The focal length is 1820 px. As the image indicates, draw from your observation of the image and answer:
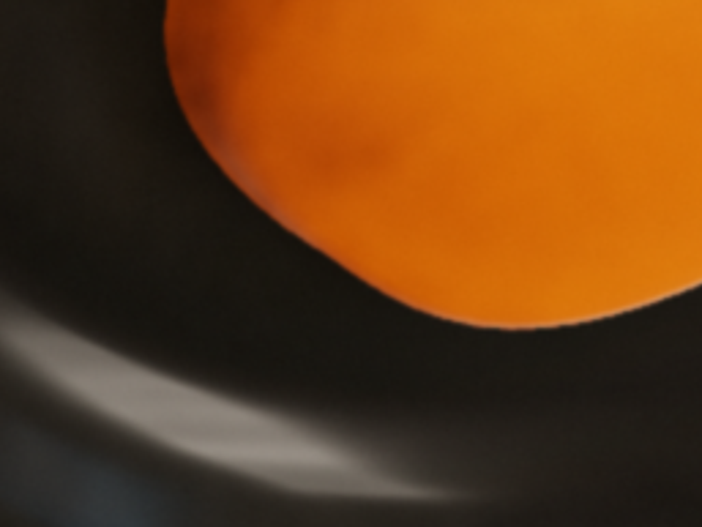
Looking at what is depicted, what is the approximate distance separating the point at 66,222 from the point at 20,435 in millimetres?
33

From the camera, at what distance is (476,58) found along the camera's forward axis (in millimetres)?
185

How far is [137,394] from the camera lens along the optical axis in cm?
24.5

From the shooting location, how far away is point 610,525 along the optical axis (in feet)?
0.846

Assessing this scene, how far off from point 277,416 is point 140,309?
2.8 centimetres

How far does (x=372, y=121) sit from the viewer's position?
0.192m

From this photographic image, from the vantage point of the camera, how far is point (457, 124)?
0.194m

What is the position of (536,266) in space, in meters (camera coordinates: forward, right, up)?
(0.211, 0.021, 0.000)

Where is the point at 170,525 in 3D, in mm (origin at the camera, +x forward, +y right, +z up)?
(247, -24, -36)

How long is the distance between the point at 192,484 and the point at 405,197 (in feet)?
0.214

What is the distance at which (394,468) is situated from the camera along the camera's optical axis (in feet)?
0.844

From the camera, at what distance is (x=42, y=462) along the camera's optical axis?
0.238 meters

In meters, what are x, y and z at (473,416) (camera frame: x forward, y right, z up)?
(0.256, 0.017, -0.021)

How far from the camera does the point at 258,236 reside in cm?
22.3

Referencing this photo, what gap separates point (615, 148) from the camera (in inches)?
7.65
